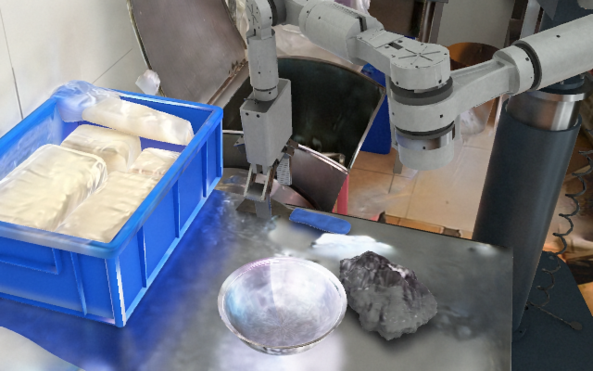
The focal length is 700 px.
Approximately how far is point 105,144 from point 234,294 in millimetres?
395

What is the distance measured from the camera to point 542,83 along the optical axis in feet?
2.522

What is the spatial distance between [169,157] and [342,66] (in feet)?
2.081

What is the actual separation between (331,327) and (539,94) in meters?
0.643

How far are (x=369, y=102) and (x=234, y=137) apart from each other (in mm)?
433

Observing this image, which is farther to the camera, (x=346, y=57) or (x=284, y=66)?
(x=284, y=66)

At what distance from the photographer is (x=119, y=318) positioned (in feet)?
3.208

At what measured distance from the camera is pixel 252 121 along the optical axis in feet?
3.231

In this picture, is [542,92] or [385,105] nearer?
[542,92]

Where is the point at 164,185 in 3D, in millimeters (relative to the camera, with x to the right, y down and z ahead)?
(-194, 1, 1030)

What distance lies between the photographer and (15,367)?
0.861 metres

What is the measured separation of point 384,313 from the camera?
39.22 inches

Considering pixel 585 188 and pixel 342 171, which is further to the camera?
pixel 585 188

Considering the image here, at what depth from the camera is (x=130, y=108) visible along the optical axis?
1.234m

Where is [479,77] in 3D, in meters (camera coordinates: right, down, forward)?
(0.195, -0.115, 0.747)

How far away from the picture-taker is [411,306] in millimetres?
1002

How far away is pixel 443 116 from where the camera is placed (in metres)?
0.723
